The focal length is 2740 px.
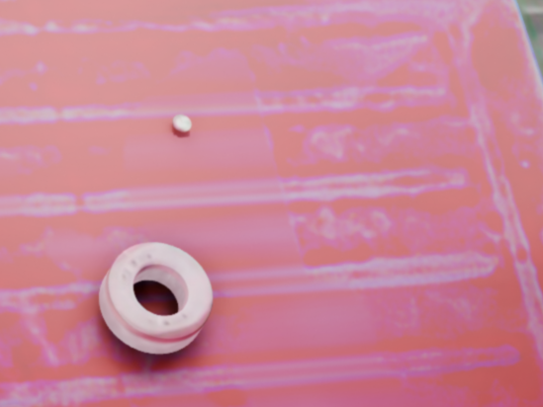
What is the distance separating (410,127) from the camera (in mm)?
1148

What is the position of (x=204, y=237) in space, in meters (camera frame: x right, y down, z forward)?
(-0.027, 0.014, 1.088)

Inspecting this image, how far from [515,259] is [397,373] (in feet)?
0.270

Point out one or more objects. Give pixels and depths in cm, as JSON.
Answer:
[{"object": "pale pink tape roll", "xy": [121, 295], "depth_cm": 104.6}]

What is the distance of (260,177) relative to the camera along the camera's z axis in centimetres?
111.1

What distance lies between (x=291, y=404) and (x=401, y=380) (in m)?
0.049

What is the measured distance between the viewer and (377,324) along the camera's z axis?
1094 millimetres

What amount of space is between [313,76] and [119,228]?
0.396 ft

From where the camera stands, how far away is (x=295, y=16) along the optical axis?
45.57 inches

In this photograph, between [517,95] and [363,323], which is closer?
[363,323]

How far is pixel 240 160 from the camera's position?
111.2 centimetres

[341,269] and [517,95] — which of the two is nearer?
[341,269]

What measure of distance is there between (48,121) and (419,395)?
0.602 feet

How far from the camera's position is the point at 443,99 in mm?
1161

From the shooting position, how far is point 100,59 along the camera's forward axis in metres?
1.114

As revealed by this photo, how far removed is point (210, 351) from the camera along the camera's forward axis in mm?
1062

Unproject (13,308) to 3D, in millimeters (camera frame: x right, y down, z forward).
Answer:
(-99, 40, 1043)
